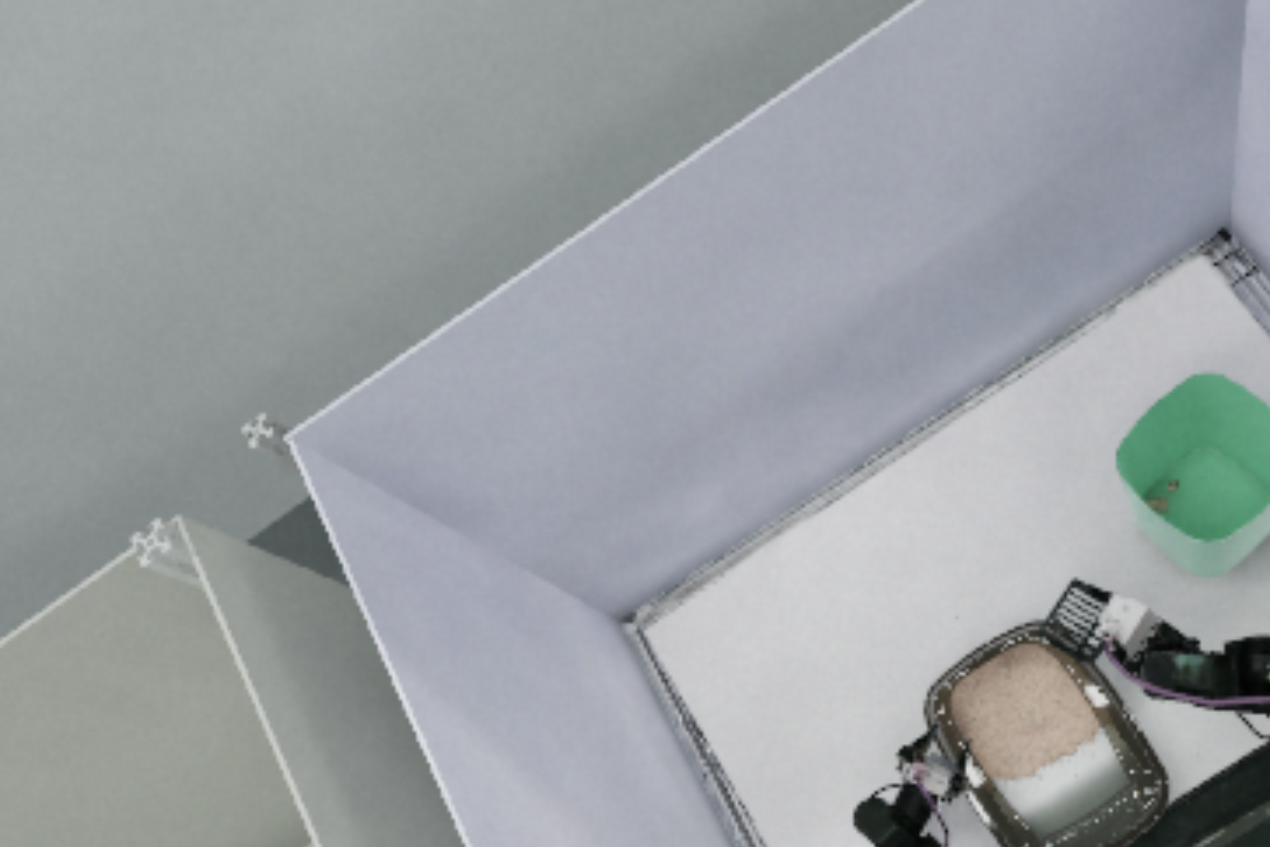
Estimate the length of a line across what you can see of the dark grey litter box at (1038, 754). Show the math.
Real size: about 27.1 cm
Opposite edges: (969, 801), (1122, 699)
Size in the image = sqrt((1122 - 969)^2 + (801 - 699)^2) = 184 px
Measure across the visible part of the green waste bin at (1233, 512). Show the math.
Real size: about 25.5 cm
Opposite edges: (1147, 411), (1269, 533)
Size in the image = sqrt((1269 - 1147)^2 + (533 - 411)^2) = 173 px
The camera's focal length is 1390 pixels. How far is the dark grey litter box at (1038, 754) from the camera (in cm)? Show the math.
Depth = focal length * real size / size in the image = 1390 * 27.1 / 184 = 204.7 cm
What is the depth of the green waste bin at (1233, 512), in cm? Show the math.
Depth = focal length * real size / size in the image = 1390 * 25.5 / 173 = 204.9 cm
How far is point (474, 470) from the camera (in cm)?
175.6
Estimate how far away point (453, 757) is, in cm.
142.5
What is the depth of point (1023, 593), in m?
2.193
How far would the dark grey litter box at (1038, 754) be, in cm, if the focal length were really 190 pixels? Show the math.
Depth = focal length * real size / size in the image = 190 * 27.1 / 184 = 28.0 cm
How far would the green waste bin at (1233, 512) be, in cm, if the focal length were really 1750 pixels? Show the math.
Depth = focal length * real size / size in the image = 1750 * 25.5 / 173 = 257.9 cm
